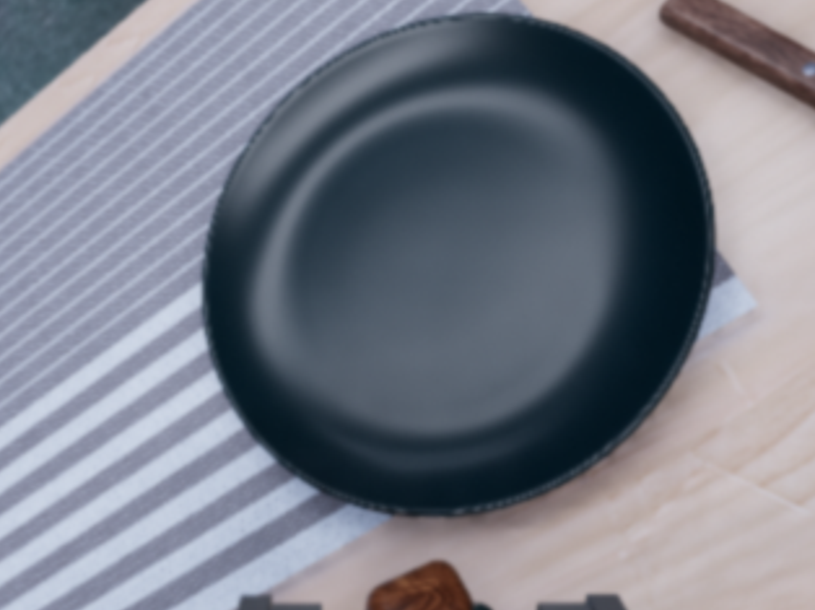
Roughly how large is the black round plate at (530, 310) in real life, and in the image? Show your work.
Real span ~ 21.1 cm
Edges: (269, 454), (648, 75)
Apparent span = sqrt((648 - 269)**2 + (454 - 75)**2) = 536 px
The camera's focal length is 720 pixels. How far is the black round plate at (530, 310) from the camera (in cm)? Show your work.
Depth = focal length * real span / apparent span = 720 * 21.1 / 536 = 28.3 cm
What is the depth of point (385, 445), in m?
0.303
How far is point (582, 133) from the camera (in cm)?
29.1
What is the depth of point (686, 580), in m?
0.263
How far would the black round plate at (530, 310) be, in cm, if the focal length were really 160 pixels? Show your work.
Depth = focal length * real span / apparent span = 160 * 21.1 / 536 = 6.3 cm
